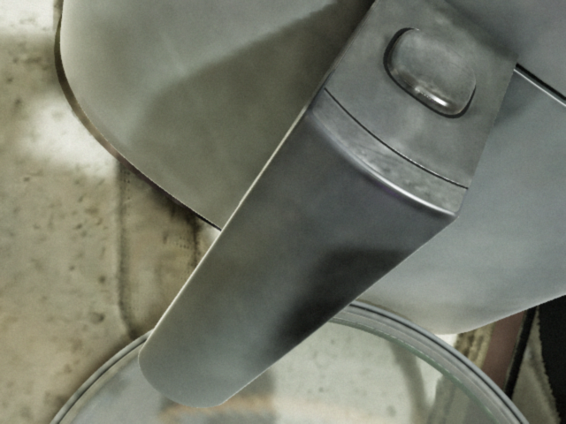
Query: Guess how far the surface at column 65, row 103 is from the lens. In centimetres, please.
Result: approx. 25.0 centimetres
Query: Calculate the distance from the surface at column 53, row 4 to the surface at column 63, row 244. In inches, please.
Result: approx. 4.8 inches
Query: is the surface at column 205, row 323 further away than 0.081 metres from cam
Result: yep
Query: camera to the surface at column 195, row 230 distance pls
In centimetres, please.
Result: approx. 24.9 centimetres
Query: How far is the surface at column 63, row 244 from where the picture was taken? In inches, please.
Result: approx. 8.9 inches
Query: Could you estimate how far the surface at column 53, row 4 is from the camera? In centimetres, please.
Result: approx. 26.7 centimetres
